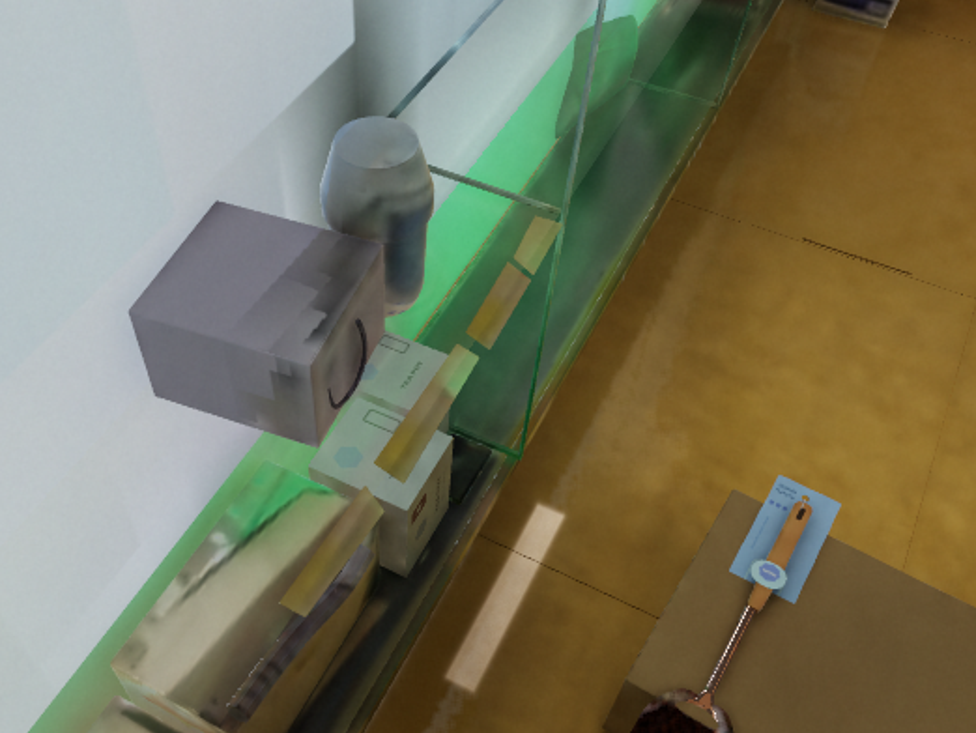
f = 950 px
<question>How wide is the grey box at (x=202, y=341)? Roughly is fine.</question>
<answer>The grey box at (x=202, y=341) has a width of 16cm.</answer>
<question>what depth is the grey rounded container at
Roughly is fine.</question>
<answer>The camera is separated from the grey rounded container by 65cm.</answer>
<question>In this image, which is closer: the grey box at (x=202, y=341) or the cardboard box at (x=941, y=696)?</question>
<answer>Between the grey box at (x=202, y=341) and the cardboard box at (x=941, y=696), the one closer to the camera is the grey box.</answer>
<question>How far is the grey rounded container at (x=361, y=180) to the blue carded spatula at (x=776, y=571)? Roughly is fine.</question>
<answer>distance from the grey rounded container at (x=361, y=180) to the blue carded spatula at (x=776, y=571) is roughly 69cm</answer>
